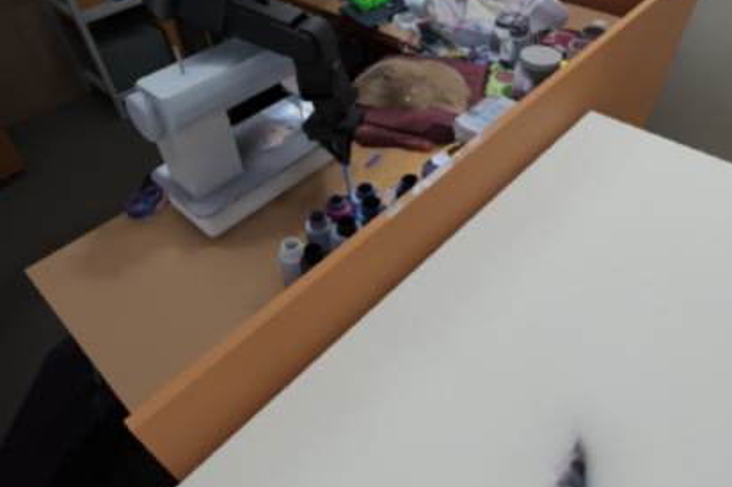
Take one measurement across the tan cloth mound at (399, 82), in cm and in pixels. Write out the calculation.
Real size ≈ 27.5 cm
Edge pixels: (355, 79), (468, 89)
Size in pixels = sqrt((468 - 355)^2 + (89 - 79)^2) = 113 px
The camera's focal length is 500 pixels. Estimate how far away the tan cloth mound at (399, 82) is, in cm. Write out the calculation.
Distance from the camera = focal length * real size / size in pixels = 500 * 27.5 / 113 = 121.7 cm
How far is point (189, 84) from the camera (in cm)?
77.9
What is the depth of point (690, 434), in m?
0.606
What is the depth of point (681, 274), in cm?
77.1
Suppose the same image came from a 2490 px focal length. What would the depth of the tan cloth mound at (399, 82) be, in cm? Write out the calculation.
Distance from the camera = focal length * real size / size in pixels = 2490 * 27.5 / 113 = 606.0 cm
